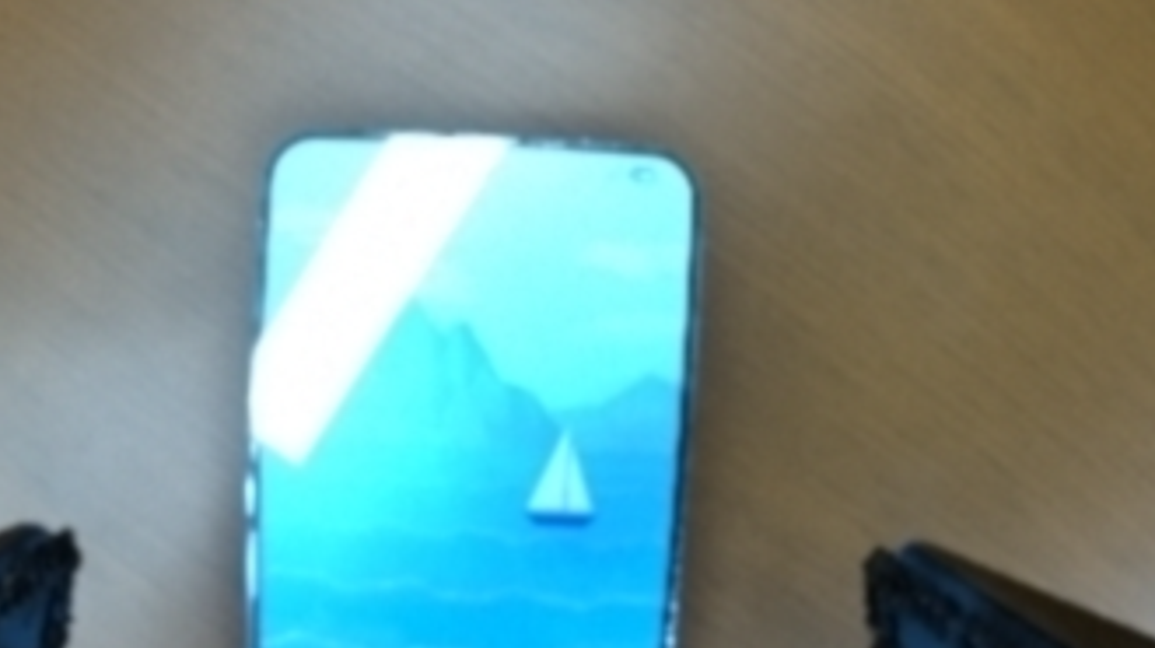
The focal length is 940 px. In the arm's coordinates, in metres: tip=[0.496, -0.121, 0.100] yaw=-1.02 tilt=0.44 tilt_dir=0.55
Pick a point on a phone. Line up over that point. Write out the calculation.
Phone: at (547, 302)
Spot straight below the gripper: (471, 484)
Error right in the image ≈ 0.011 m
Error up in the image ≈ 0.030 m
Image right, in the arm's axes = (cos(yaw), sin(yaw)) = (cos(-1.02), sin(-1.02)) = (0.523, -0.852)
Image up, in the arm's axes = (-sin(yaw), cos(yaw)) = (0.852, 0.523)
Move = error right × image right + error up × image up = 0.011 × (0.523, -0.852) + 0.030 × (0.852, 0.523) = (0.031, 0.006) m
Target = tip + move = (0.496, -0.121) + (0.031, 0.006) = (0.527, -0.115) m
Length of the move = √(0.031² + 0.006²) = 0.032 m
Lined up already (within 0.02 m)? 0.032 ≥ 0.02, so no
